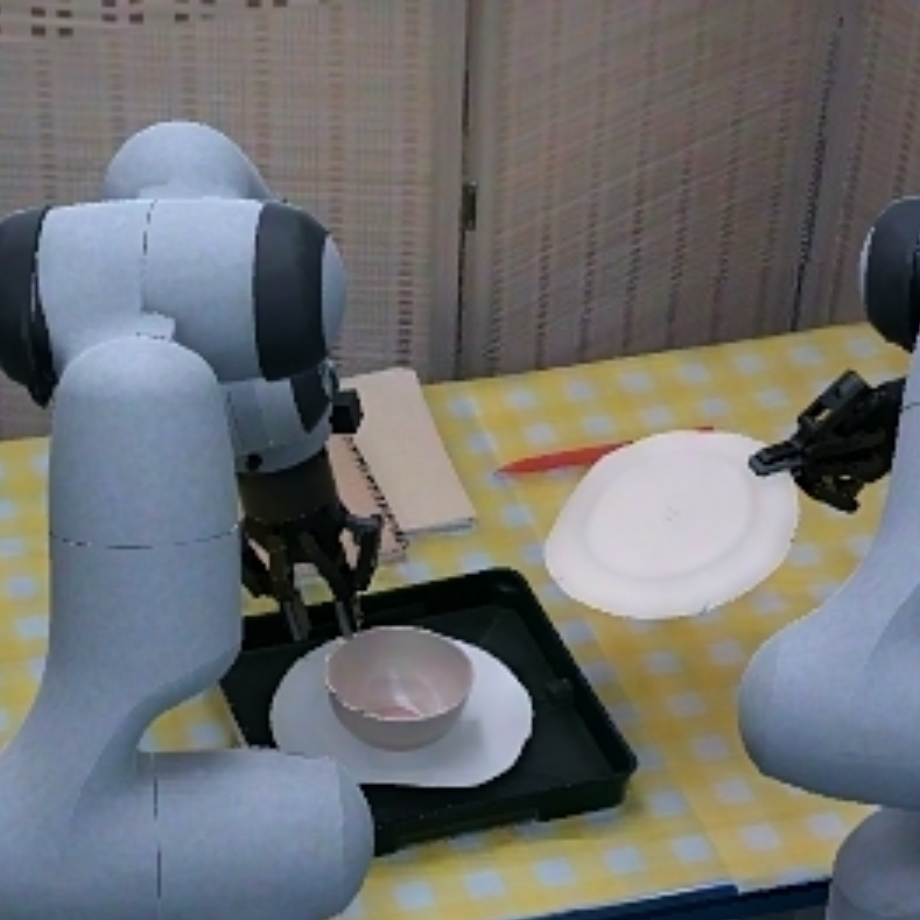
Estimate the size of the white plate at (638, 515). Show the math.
Actual span ~ 19.5 cm
Opposite edges: (553, 524), (797, 524)
Span in the image = 797 - 553 = 244 px
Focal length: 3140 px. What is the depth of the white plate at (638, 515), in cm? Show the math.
Distance = focal length * actual span / span in the image = 3140 * 19.5 / 244 = 250.9 cm
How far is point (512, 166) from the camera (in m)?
2.89
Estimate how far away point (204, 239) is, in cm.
180.5
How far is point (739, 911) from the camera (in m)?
2.36
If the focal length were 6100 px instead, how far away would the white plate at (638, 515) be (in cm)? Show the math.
Distance = focal length * actual span / span in the image = 6100 * 19.5 / 244 = 487.5 cm
